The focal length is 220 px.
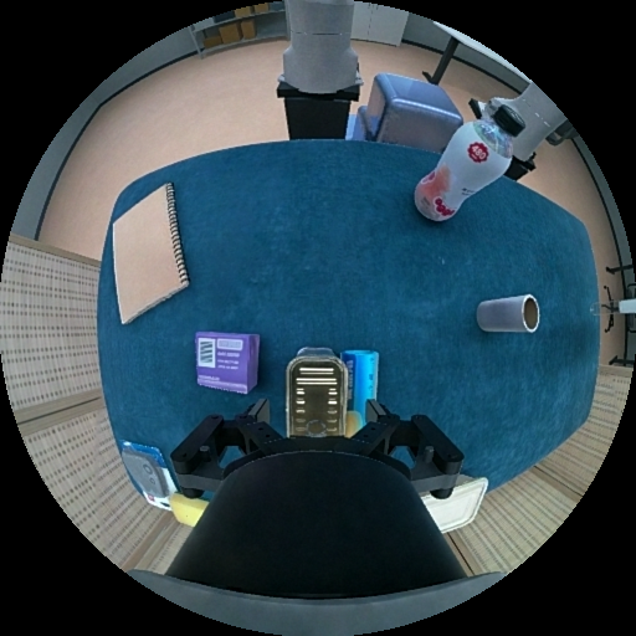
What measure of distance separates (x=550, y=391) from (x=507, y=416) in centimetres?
17.6

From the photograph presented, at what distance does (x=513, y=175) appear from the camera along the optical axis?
0.341 meters

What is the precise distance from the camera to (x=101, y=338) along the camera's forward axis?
0.900 feet

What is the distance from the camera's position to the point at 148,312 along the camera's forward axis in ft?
0.908

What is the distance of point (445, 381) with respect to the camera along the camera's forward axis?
0.909 ft

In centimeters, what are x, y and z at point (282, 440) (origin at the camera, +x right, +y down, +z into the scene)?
(-1.6, 5.6, 8.9)

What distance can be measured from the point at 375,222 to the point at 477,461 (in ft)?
1.501

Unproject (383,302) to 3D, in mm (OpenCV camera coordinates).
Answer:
(85, -20, 280)

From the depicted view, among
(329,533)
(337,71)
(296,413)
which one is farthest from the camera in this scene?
(337,71)

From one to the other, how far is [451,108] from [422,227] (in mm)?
387

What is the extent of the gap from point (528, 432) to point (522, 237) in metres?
0.416

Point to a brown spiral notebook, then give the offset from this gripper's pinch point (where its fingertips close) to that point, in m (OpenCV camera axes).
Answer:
(163, 267), offset (-0.232, -0.153, 0.092)

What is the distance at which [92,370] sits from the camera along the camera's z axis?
1.433ft

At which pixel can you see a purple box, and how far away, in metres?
(240, 359), 0.230 metres

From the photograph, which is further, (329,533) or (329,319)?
(329,319)

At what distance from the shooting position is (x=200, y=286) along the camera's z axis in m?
0.279

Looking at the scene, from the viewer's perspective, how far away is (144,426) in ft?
0.888

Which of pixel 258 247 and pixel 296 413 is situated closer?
pixel 296 413

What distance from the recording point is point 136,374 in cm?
27.3

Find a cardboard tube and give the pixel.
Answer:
[527,312]

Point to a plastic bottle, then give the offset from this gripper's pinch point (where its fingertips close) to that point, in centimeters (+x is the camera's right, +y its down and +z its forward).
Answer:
[477,155], offset (15.4, -23.3, -4.6)
